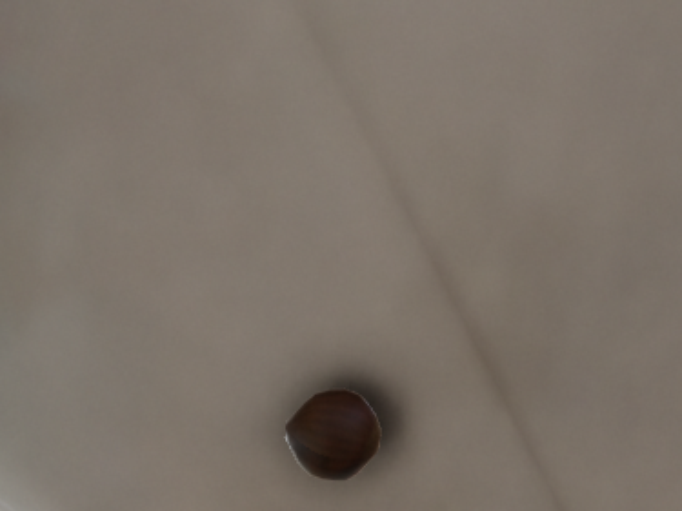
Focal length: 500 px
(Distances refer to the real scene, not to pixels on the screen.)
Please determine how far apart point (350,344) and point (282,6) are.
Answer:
approx. 9.9 centimeters
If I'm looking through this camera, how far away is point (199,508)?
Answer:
approx. 16.6 centimeters
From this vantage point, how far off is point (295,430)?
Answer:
approx. 13.1 centimeters
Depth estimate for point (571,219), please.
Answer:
approx. 11.9 centimeters
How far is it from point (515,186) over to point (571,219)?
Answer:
approx. 1.7 centimeters
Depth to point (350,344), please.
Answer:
approx. 14.0 centimeters
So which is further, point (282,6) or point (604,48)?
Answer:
point (282,6)
